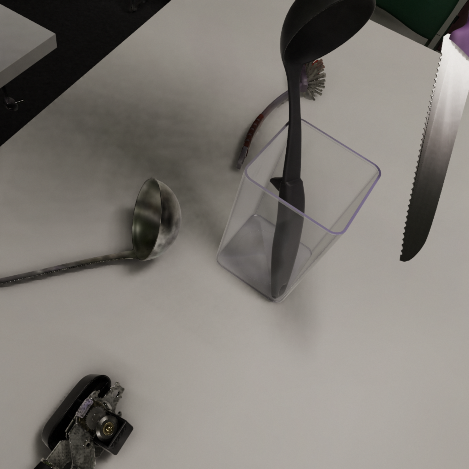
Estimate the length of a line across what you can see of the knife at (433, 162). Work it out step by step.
Physical span ≈ 20.8 cm
Edge pixels: (413, 256), (464, 25)
Apparent span = √((464 - 413)² + (256 - 25)²) = 237 px
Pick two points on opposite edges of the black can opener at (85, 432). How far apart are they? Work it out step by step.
Physical span ≈ 6.5 cm
Edge pixels: (55, 410), (115, 455)
Apparent span = √((115 - 55)² + (455 - 410)²) = 75 px
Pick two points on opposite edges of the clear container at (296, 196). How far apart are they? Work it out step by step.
Physical span ≈ 18.6 cm
Edge pixels: (242, 282), (334, 138)
Apparent span = √((334 - 242)² + (282 - 138)²) = 171 px
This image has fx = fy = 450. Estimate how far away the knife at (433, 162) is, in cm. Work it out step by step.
Depth = focal length × physical span / apparent span = 450 × 20.8 / 237 = 39.5 cm
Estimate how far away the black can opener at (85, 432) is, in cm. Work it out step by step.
Depth = focal length × physical span / apparent span = 450 × 6.5 / 75 = 39.0 cm
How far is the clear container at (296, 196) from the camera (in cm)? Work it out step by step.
Depth = focal length × physical span / apparent span = 450 × 18.6 / 171 = 48.9 cm
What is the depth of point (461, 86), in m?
0.401
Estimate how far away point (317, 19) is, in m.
0.425
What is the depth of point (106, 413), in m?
0.405
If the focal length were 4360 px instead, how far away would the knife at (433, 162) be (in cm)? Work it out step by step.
Depth = focal length × physical span / apparent span = 4360 × 20.8 / 237 = 382.6 cm
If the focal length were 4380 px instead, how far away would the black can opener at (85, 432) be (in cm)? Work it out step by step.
Depth = focal length × physical span / apparent span = 4380 × 6.5 / 75 = 379.6 cm
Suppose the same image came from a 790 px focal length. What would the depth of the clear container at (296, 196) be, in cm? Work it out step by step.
Depth = focal length × physical span / apparent span = 790 × 18.6 / 171 = 85.9 cm
